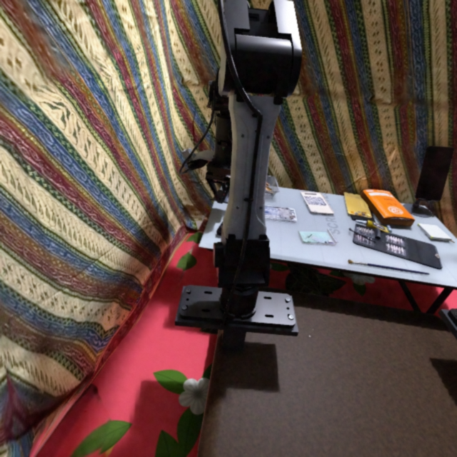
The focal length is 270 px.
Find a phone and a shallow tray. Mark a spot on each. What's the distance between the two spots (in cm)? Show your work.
Phone: pixel (435, 158), depth ≈ 78.8 cm
Shallow tray: pixel (302, 235), depth ≈ 69.5 cm
Offset in the image plane ≈ 46.4 cm
Depth offset = 78.8 − 69.5 = 9.3 cm
Straight-line distance = √(offset in the image plane² + depth offset²) = √(46.4² + 9.3²) = 47.3 cm
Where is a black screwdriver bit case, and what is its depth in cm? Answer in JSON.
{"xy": [392, 248], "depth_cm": 66.9}
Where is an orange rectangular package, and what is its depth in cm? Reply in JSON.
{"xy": [390, 208], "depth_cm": 78.3}
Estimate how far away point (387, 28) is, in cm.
67.3
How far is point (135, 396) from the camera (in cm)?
53.7
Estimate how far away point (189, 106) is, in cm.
79.1
